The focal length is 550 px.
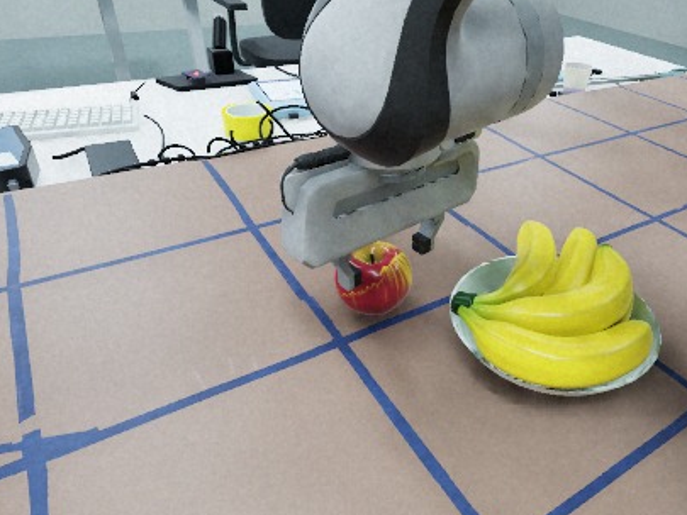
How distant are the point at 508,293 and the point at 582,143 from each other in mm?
597

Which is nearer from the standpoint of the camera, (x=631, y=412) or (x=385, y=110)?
(x=385, y=110)

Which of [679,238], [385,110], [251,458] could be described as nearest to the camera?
[385,110]

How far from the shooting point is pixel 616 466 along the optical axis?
1.311 ft

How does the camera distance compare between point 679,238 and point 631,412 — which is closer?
point 631,412

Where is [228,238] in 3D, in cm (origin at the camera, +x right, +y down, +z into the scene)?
(-13.1, -2.5, 70.2)

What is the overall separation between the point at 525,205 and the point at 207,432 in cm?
50.4

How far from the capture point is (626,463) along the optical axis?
401mm

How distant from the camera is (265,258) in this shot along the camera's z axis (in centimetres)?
66.3

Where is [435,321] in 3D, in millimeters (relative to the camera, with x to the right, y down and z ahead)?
(96, 64, 555)

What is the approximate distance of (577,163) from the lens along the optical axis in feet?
2.83

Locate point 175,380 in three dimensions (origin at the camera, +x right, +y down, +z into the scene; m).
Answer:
(-0.137, 0.104, 0.512)

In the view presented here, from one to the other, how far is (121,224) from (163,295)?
0.17 m

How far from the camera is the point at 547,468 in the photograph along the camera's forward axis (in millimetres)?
406

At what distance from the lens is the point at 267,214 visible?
2.454ft

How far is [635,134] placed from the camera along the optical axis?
3.162 ft

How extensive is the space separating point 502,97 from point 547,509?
0.29 meters

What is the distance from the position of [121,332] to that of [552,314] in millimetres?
398

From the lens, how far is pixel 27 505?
1.396 ft

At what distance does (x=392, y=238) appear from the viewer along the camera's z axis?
0.69 meters

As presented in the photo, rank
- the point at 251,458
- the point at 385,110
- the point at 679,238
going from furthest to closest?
the point at 679,238
the point at 251,458
the point at 385,110

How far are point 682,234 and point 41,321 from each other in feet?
2.43
